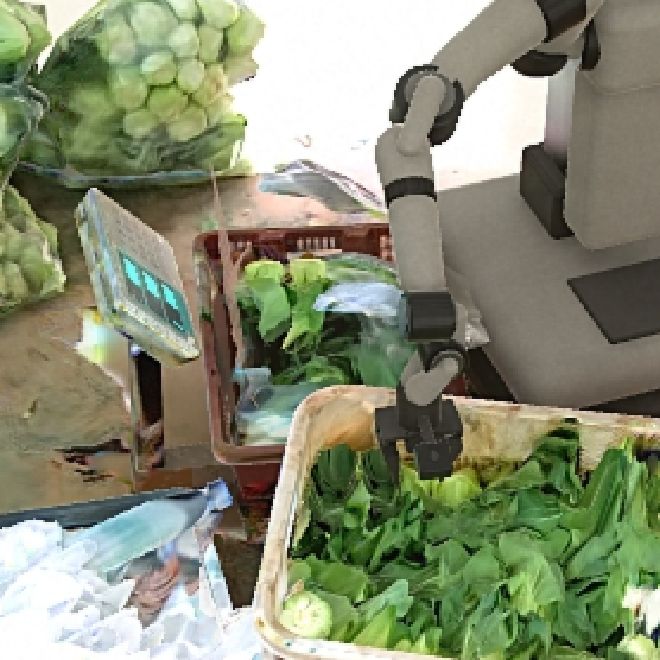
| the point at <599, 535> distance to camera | 352 cm |
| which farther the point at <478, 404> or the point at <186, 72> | The point at <186, 72> |
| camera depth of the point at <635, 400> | 393 cm |
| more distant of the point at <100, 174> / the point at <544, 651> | The point at <100, 174> |
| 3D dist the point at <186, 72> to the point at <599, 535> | 113 cm |
